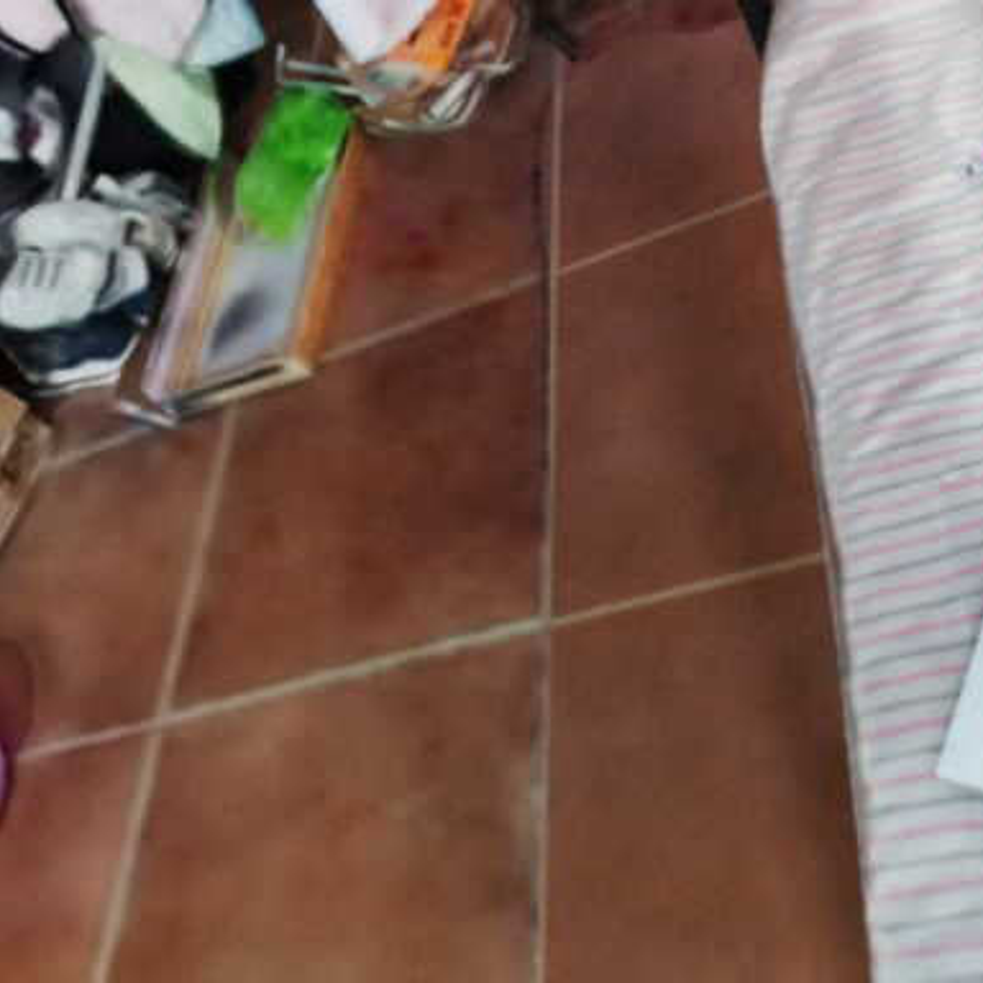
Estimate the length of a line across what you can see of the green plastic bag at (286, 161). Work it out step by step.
Real size ≈ 12.4 cm
Opposite edges: (253, 145), (317, 177)
Apparent size = sqrt((317 - 253)^2 + (177 - 145)^2) = 72 px
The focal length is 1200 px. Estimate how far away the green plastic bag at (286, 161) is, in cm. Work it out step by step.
Distance = focal length * real size / apparent size = 1200 * 12.4 / 72 = 206.7 cm
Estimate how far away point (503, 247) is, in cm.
188.7
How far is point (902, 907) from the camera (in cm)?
60.7
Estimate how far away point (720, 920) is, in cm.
112.5
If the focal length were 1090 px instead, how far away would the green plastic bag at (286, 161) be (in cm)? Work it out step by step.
Distance = focal length * real size / apparent size = 1090 * 12.4 / 72 = 187.7 cm
